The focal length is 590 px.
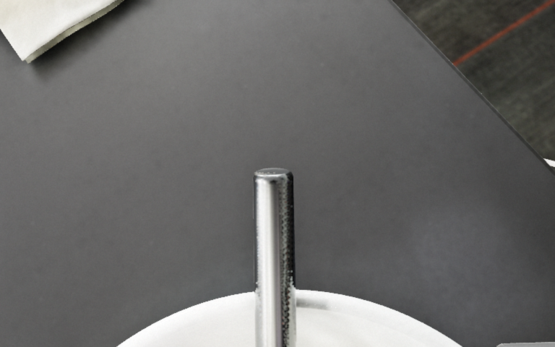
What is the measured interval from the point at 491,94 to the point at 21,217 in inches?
35.82

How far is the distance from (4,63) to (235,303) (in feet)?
0.538

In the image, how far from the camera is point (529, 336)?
0.629ft

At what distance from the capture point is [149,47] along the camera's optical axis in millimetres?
239

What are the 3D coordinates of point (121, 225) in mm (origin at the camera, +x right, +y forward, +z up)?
(-57, 213, -19)

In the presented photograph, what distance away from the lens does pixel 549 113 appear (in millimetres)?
971

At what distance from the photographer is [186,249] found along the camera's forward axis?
208 mm

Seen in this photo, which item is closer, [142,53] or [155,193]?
[155,193]

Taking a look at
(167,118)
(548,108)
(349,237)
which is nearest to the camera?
(349,237)

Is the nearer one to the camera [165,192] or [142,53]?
[165,192]

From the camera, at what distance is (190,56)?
237 mm

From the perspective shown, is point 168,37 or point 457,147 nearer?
point 457,147

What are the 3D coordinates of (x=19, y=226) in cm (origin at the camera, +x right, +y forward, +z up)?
(-9.4, 21.5, -1.9)

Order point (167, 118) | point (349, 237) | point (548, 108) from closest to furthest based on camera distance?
point (349, 237) < point (167, 118) < point (548, 108)

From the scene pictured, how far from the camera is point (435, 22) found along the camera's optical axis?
104.6cm

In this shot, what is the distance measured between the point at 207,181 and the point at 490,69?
35.41 inches

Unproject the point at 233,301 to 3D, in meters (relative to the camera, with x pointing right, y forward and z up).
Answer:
(-0.010, 0.136, -0.030)

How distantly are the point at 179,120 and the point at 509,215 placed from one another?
0.414 feet

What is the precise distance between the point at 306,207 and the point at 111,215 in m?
0.071

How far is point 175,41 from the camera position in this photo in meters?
0.239

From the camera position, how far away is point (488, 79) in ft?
3.282

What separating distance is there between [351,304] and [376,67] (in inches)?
4.79

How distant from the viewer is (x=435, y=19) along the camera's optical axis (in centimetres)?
104.8
